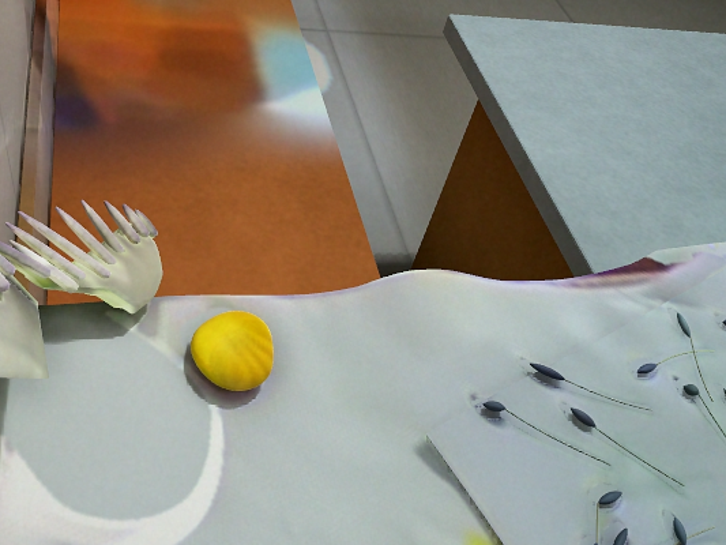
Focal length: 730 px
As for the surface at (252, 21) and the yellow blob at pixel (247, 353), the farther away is the surface at (252, 21).
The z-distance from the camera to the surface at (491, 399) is 246 mm.
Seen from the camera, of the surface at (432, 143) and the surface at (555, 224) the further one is the surface at (432, 143).
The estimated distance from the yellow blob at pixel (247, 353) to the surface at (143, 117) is 717 mm.
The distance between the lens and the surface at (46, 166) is 763 mm.
